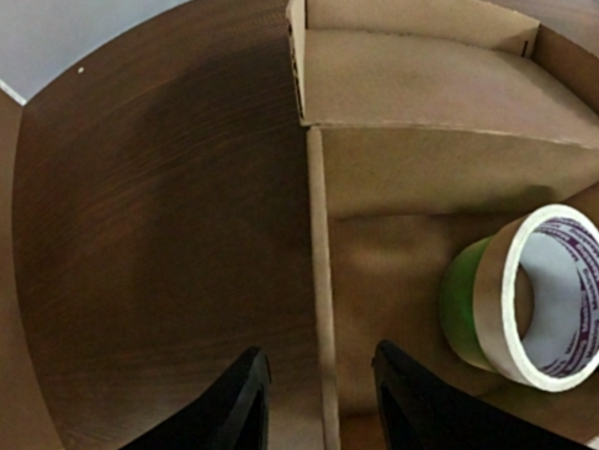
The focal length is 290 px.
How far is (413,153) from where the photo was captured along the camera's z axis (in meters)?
0.106

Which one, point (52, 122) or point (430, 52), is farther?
point (52, 122)

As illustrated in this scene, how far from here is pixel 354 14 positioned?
163 millimetres

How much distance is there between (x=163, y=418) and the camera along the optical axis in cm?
15.6

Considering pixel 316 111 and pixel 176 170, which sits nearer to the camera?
pixel 316 111

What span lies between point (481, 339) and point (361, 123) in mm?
108

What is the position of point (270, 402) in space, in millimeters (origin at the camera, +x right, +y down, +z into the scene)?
(-20, 109, 157)

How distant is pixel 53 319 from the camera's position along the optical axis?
0.179 metres

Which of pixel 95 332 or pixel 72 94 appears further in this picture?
pixel 72 94

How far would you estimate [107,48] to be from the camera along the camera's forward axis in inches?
10.40

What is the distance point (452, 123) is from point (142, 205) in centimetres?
20.5

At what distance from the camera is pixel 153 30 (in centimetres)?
26.2

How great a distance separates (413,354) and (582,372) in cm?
10.2

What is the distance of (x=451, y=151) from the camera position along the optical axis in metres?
0.103

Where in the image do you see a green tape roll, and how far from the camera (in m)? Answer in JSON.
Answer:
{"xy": [560, 274], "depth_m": 0.131}

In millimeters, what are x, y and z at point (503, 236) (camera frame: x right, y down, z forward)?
(94, 4, 112)

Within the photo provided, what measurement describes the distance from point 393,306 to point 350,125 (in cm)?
12.0

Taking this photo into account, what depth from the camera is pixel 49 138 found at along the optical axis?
23.2cm
